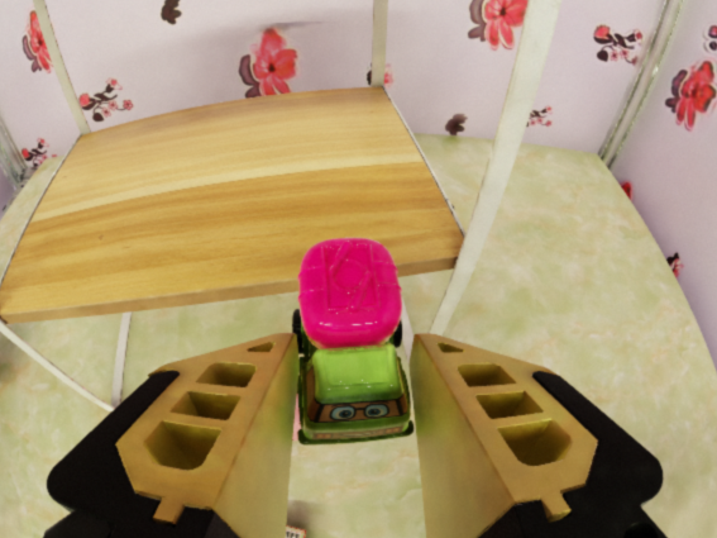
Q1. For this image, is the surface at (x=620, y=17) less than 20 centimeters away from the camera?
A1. No.

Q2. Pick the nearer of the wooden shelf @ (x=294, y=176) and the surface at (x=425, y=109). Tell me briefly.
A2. Looks like the wooden shelf @ (x=294, y=176).

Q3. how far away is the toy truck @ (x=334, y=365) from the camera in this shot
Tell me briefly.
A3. It's about 7.5 centimeters away.

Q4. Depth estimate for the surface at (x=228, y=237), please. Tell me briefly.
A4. It's about 17.4 centimeters away.

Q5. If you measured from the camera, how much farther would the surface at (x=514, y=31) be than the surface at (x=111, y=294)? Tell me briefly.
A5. 23.6 centimeters, approximately.

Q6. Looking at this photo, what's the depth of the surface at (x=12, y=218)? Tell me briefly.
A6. Roughly 40.4 centimeters from the viewpoint.

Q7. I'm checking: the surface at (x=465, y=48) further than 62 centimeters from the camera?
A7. No.

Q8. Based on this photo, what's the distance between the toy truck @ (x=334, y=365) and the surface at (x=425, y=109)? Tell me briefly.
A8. Around 50.8 centimeters, point to point.

